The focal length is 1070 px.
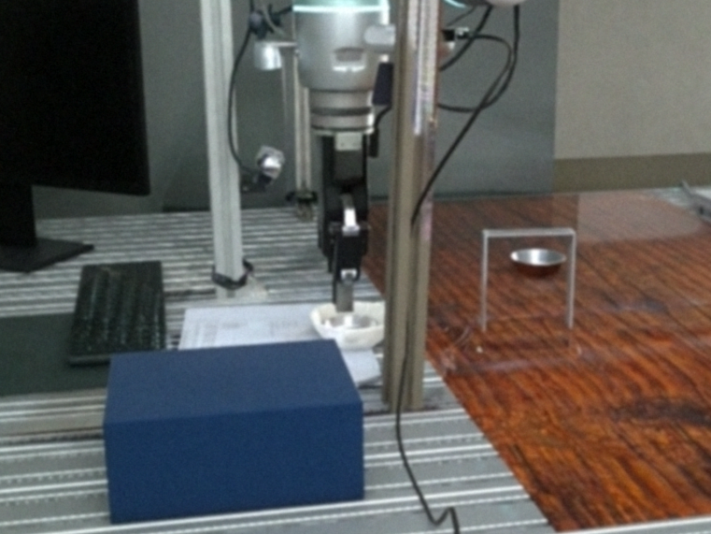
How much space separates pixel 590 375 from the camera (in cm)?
111.7

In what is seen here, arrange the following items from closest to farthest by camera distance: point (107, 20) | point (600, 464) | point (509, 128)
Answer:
point (600, 464) → point (107, 20) → point (509, 128)

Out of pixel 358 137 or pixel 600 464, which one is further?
pixel 358 137

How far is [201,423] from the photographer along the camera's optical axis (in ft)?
2.72

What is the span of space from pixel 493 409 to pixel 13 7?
35.41 inches

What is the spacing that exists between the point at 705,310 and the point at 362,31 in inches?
22.20

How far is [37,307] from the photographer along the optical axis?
4.511ft

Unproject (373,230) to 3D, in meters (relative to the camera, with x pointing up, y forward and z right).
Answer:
(0.059, 1.725, 0.029)

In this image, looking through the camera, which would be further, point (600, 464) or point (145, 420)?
point (600, 464)

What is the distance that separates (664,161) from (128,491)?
75.88 inches

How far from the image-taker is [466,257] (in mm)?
1562

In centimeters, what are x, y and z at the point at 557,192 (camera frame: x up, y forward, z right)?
(15.2, 217.6, 41.1)

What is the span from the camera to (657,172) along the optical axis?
2.36m

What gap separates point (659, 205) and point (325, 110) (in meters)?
0.94

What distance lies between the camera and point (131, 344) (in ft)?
3.86

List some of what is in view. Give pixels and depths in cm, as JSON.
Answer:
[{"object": "dark blue box", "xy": [200, 425], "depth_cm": 82.8}, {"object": "computer screen", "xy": [28, 65], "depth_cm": 149.7}, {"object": "small metal dish", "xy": [541, 262], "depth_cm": 151.1}, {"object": "black keyboard", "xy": [131, 312], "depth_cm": 128.2}]

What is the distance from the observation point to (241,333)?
1253 millimetres

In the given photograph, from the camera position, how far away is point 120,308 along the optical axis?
1.30 metres
